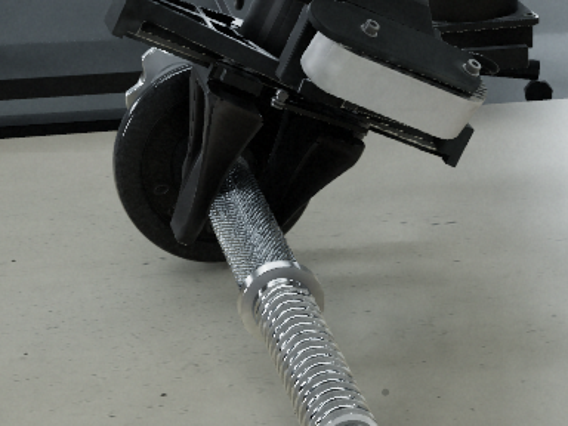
Tell me the distance between the camera and the spot at x=386, y=19. (in cm)
=> approx. 82.9cm
Report the depth value at the silver dumbbell bar at x=321, y=397. (in cm)
=> approx. 73.9cm
How far does the camera sit from the spot at x=462, y=68 (cm)?
=> approx. 83.0cm
